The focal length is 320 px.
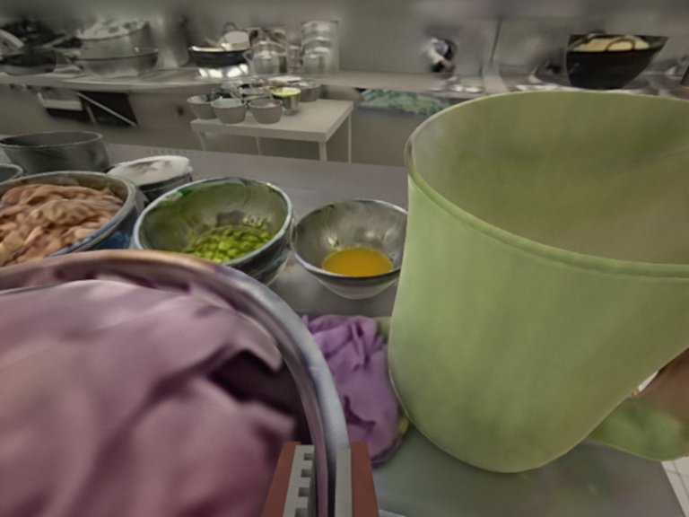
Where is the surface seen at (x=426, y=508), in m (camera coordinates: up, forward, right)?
(-0.169, 0.214, 0.055)

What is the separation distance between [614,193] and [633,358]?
11.4 cm

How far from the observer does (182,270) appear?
12.3cm

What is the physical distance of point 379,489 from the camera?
0.731 feet

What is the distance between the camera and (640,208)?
0.19 m

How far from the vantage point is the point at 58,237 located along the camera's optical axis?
1.065ft

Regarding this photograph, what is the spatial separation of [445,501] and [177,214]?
380 millimetres

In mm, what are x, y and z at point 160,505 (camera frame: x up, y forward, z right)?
(-50, 64, -37)

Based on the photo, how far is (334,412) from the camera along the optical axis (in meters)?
0.08

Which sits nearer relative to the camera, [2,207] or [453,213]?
[453,213]

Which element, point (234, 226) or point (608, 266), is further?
point (234, 226)

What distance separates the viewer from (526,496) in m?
0.22

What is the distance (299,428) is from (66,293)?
0.264 feet

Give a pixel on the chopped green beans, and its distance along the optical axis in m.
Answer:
(242, 237), 0.373 m

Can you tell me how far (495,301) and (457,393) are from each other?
0.09m

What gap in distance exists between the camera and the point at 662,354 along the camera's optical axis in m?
0.14

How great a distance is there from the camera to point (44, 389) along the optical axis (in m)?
0.07

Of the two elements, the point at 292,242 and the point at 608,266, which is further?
the point at 292,242
